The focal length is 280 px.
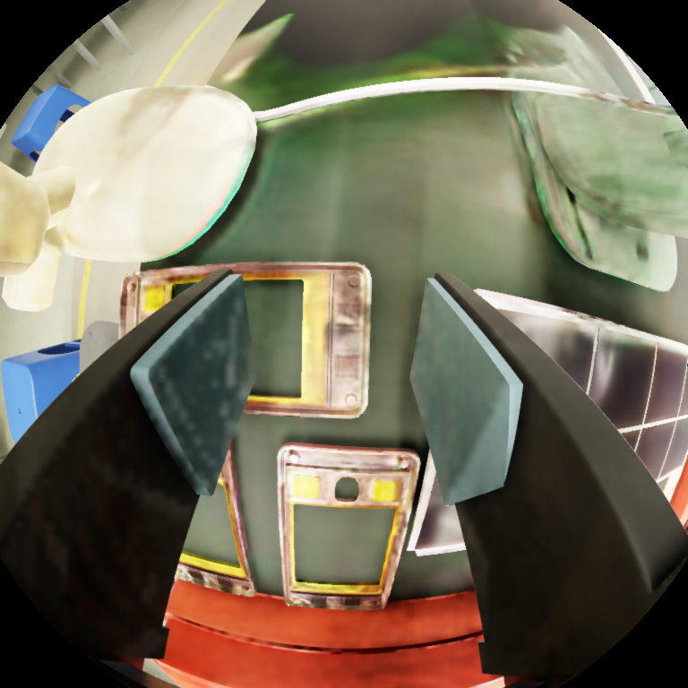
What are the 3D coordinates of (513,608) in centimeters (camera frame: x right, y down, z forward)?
(2.0, 3.2, 1.8)

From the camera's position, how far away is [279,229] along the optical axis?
0.088 m

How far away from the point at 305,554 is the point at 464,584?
0.087 m

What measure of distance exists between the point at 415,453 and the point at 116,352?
87 millimetres

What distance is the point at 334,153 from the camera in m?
0.086

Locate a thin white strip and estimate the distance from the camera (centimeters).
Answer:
[519, 86], 4.8 centimeters

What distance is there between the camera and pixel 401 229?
88mm

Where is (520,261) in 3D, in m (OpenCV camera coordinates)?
(0.068, -0.032, 0.089)

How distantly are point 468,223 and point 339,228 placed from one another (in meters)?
0.047

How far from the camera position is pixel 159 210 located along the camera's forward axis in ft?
0.230

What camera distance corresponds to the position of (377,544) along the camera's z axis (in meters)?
0.095

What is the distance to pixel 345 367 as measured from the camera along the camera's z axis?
3.44 inches

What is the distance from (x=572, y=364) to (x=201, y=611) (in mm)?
187

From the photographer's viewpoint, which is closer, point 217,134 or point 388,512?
point 217,134

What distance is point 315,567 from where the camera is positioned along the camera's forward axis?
0.095 m

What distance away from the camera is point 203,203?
7.5 cm
